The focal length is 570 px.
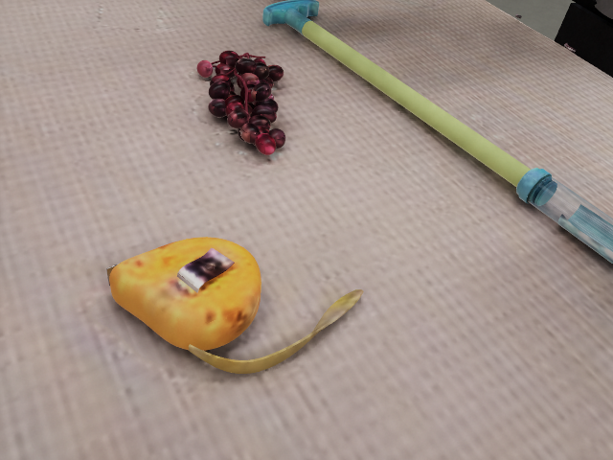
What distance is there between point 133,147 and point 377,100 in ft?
0.817

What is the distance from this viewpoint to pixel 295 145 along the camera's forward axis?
0.508 m

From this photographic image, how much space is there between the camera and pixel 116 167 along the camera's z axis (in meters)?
0.458

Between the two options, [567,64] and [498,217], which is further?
[567,64]

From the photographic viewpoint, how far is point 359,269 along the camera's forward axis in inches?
16.10

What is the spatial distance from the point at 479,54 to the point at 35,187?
20.36 inches

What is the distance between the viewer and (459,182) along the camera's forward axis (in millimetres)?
497

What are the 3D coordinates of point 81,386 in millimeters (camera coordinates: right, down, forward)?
(-126, 88, 320)

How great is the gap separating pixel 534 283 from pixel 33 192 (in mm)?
380

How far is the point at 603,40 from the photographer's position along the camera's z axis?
0.815m

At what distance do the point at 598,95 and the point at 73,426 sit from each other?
0.624 meters

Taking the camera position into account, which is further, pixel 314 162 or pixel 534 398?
pixel 314 162

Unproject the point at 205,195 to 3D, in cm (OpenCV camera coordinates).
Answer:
(-7.9, -2.7, 44.6)

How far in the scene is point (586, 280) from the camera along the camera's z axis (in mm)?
428

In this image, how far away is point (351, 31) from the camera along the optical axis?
68.9cm

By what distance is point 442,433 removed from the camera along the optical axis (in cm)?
32.5

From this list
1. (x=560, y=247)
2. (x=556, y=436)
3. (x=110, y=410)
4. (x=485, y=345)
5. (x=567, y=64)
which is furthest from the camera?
(x=567, y=64)
